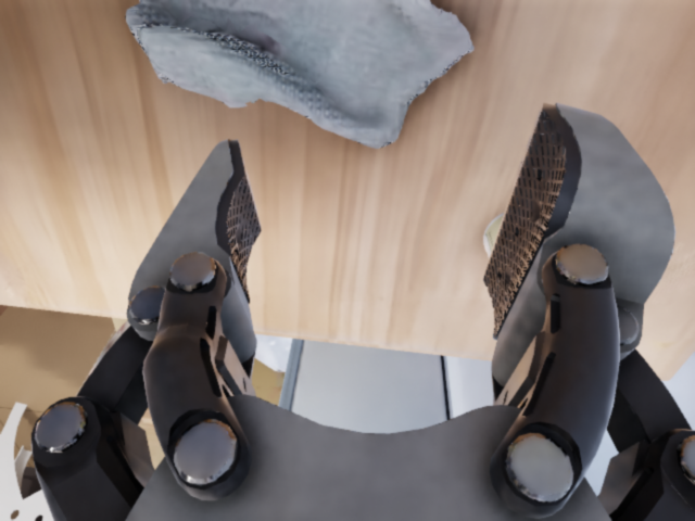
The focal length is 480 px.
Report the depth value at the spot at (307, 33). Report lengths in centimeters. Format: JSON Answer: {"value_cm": 19}
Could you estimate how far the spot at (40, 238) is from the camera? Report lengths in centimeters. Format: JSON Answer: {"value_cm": 30}
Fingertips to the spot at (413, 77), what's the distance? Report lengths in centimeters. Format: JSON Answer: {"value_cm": 9}
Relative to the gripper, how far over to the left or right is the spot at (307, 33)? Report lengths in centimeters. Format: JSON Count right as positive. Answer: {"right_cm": -3}
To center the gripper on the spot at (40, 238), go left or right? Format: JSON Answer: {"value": "left"}
